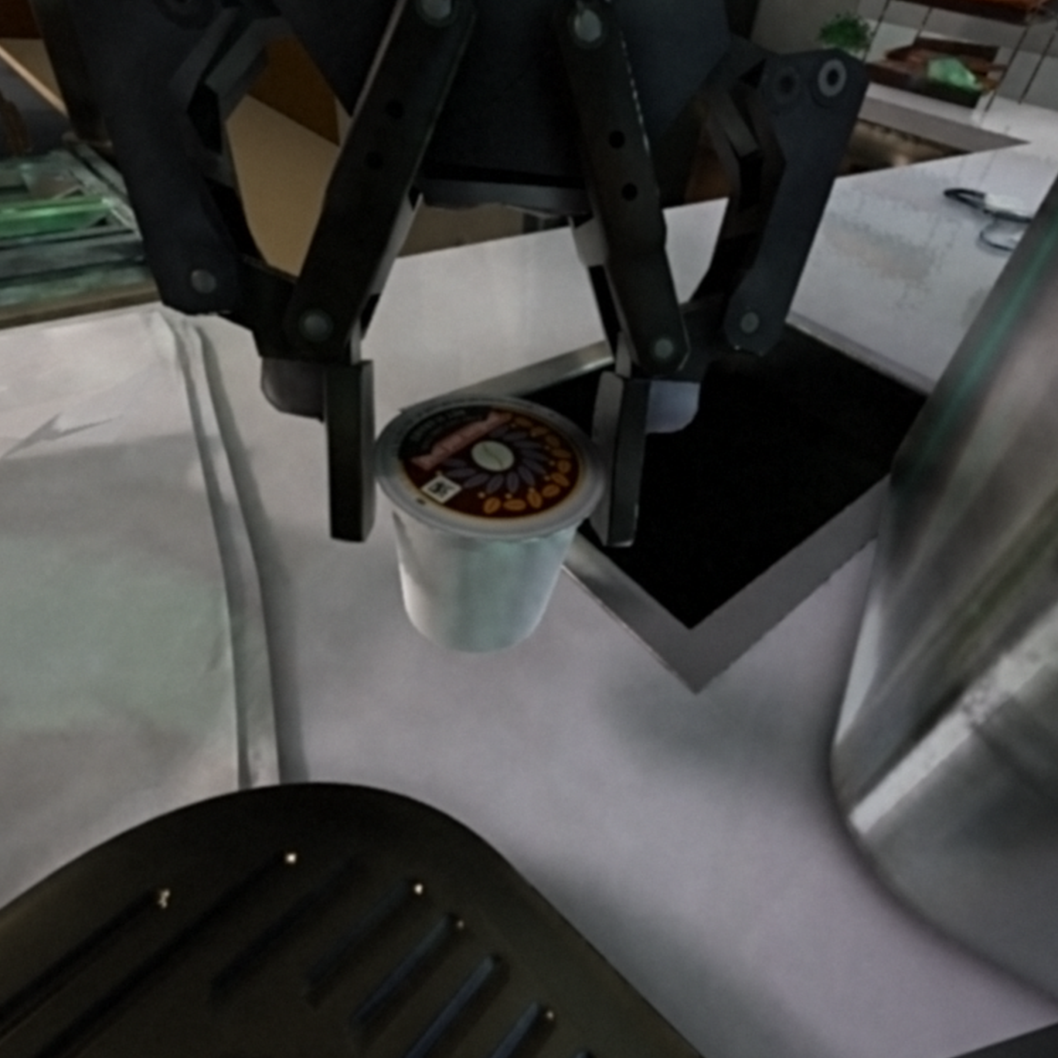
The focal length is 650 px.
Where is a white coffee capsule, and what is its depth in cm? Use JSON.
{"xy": [540, 478], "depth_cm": 13.8}
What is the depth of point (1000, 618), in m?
0.132
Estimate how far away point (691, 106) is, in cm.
166.3
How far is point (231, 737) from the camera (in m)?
0.173
